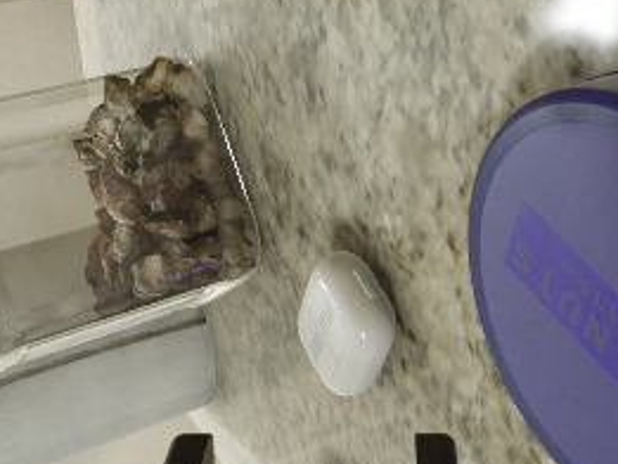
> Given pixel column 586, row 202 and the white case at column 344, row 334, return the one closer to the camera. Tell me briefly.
Pixel column 586, row 202 is closest.
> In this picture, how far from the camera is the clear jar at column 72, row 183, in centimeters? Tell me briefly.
44.8 cm.
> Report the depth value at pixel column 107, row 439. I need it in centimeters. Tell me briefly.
It's about 61.4 cm away.
